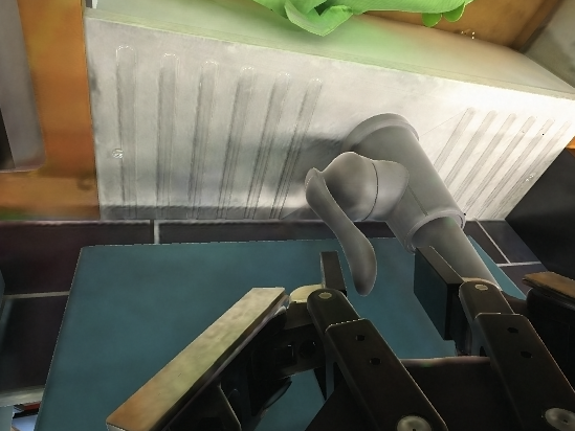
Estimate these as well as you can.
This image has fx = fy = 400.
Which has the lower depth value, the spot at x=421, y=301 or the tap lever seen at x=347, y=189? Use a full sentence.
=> Of the spot at x=421, y=301 and the tap lever seen at x=347, y=189, the shallower in depth is the spot at x=421, y=301.
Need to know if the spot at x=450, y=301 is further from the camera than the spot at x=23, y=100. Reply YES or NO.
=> NO.
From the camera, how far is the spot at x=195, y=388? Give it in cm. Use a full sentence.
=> Along the camera's viewing axis, the spot at x=195, y=388 is 8 centimeters out.
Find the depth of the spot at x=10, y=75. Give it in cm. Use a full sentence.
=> The distance from the camera to the spot at x=10, y=75 is 17 centimeters.
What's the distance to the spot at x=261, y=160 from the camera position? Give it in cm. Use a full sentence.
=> The estimated depth of the spot at x=261, y=160 from the camera is 24 centimeters.
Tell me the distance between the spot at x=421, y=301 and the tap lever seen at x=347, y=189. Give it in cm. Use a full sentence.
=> The tap lever seen at x=347, y=189 lies at a distance from the spot at x=421, y=301 of about 6 centimeters.
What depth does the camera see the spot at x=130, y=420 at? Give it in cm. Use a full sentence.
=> The z-distance from the camera to the spot at x=130, y=420 is 7 centimeters.
